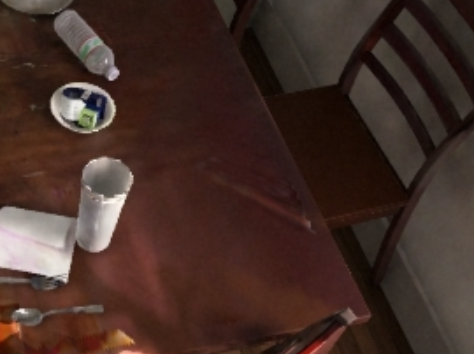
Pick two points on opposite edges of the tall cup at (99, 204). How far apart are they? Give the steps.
Real size ≈ 7.3 cm
Edge pixels: (81, 201), (120, 208)
Apparent size = √((120 − 81)² + (208 − 201)²) = 40 px
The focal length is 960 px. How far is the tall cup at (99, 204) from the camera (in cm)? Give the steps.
Distance = focal length × real size / apparent size = 960 × 7.3 / 40 = 175.2 cm
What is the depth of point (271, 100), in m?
2.569
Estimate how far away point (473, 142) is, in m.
2.371
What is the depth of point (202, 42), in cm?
222.8
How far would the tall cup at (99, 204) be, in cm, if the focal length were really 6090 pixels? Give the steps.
Distance = focal length × real size / apparent size = 6090 × 7.3 / 40 = 1111.4 cm
